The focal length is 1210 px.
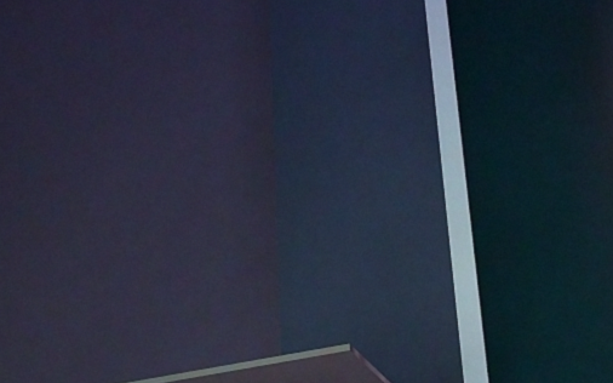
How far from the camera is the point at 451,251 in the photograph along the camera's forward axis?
256.1cm

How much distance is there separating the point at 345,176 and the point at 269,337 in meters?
0.94

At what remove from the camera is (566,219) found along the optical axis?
2509 millimetres

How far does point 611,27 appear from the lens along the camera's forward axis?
266.4 cm

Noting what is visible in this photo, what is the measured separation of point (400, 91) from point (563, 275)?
0.60 metres

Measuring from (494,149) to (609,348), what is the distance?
0.53 m

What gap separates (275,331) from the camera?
3.52m

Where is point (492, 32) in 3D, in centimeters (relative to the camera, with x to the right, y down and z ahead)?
(42.9, -36.9, 276.9)

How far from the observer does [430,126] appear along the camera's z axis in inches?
106.44

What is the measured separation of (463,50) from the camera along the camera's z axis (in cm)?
277.6

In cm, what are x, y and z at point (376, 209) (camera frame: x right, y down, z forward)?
(15.4, 3.9, 266.4)

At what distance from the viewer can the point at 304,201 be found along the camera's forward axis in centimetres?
273.7

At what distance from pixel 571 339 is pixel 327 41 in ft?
3.15

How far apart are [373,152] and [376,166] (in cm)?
3.8

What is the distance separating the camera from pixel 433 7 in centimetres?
284.2

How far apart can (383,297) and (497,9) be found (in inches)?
29.25

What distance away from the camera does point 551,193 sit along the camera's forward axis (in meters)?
2.55

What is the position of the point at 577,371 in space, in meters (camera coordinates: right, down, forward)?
(0.538, 0.359, 2.366)
